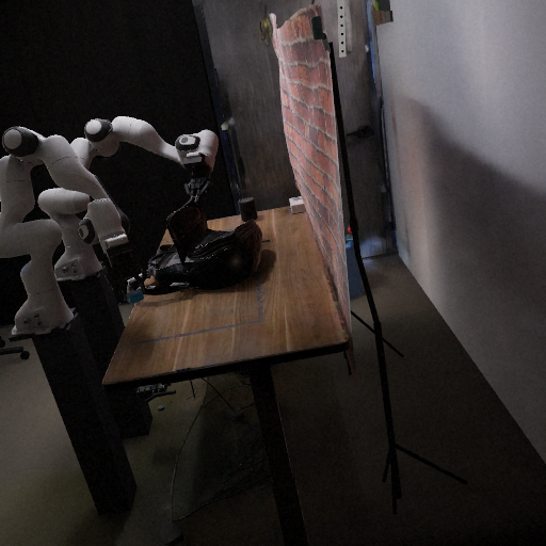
Work out how much farther the dark cylinder @ x=250, y=203 lies from the camera than the black backpack @ x=219, y=265 does. [meters]
0.73 m
How far away does pixel x=251, y=423 sit from the point where this was shot? [meters]
2.88 m
How far is pixel x=130, y=414 from where the picture was taken? [meters]
2.89 m
